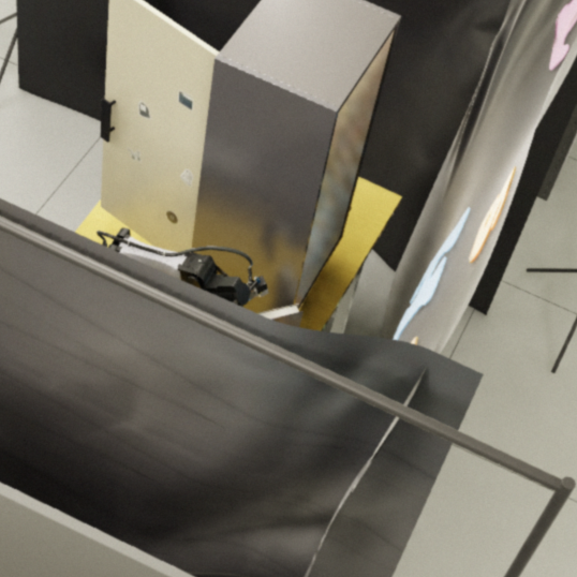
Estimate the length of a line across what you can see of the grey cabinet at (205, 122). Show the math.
Physical size ~ 69.4 cm
Endpoints: (105, 96), (361, 164)
Apparent size = sqrt((361 - 105)**2 + (164 - 96)**2) = 265 px
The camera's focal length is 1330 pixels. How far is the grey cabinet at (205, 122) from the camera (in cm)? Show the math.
Depth = focal length * physical size / apparent size = 1330 * 69.4 / 265 = 348.3 cm
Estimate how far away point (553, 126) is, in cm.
420.2
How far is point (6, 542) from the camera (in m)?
2.259
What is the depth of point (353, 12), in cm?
322.8
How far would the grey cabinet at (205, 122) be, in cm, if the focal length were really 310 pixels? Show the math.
Depth = focal length * physical size / apparent size = 310 * 69.4 / 265 = 81.2 cm
